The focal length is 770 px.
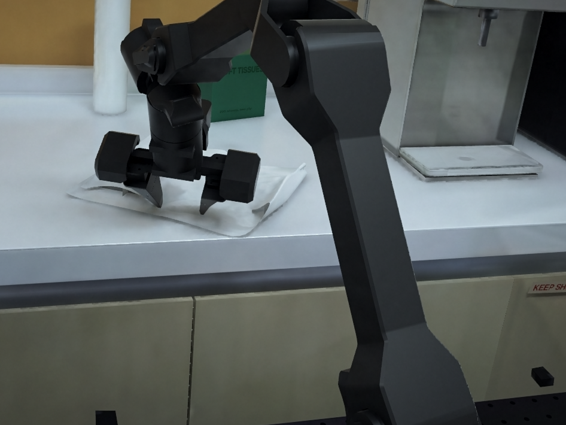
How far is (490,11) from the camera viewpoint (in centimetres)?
109.7

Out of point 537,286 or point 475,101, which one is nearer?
point 537,286

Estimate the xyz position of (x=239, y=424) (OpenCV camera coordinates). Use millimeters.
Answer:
(-61, 295, 1076)

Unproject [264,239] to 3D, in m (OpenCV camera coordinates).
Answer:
(-0.023, 0.033, 0.947)

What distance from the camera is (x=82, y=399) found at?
38.72 inches

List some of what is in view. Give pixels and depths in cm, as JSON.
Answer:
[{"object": "drip tray", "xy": [462, 158], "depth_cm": 120.5}]

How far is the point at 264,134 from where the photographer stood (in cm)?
130.1

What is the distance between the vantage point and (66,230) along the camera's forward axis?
2.984 feet

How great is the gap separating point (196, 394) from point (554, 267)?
1.818ft

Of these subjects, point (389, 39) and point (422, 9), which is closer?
point (422, 9)

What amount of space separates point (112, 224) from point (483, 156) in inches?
23.82

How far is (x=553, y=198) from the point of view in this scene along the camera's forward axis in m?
1.157

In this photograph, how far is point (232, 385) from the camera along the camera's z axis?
1043mm

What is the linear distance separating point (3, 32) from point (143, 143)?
1.353 feet

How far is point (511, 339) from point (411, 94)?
40.1cm

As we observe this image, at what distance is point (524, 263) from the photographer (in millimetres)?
1128

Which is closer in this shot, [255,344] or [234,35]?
[234,35]

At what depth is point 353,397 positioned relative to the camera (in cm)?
52.9
